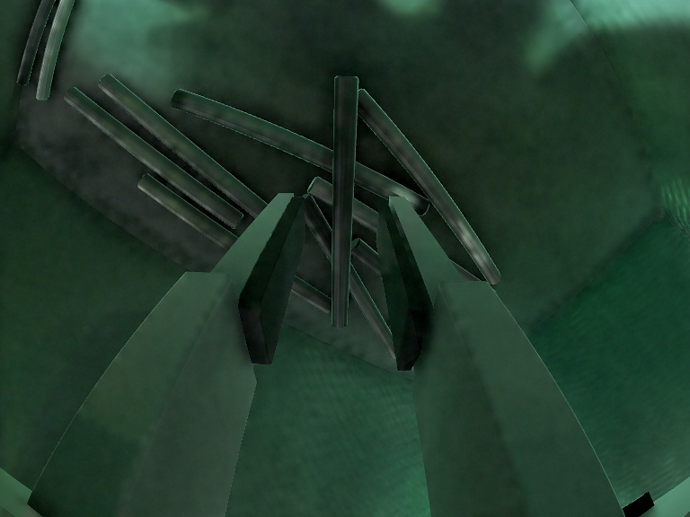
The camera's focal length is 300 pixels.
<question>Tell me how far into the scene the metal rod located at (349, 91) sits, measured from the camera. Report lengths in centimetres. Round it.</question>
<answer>It's about 7 cm away.</answer>
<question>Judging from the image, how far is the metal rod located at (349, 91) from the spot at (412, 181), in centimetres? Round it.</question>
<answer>Just about 4 cm.</answer>
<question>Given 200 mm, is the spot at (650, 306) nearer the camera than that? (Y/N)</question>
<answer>Y</answer>
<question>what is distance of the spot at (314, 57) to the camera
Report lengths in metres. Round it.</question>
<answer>About 0.07 m from the camera.</answer>
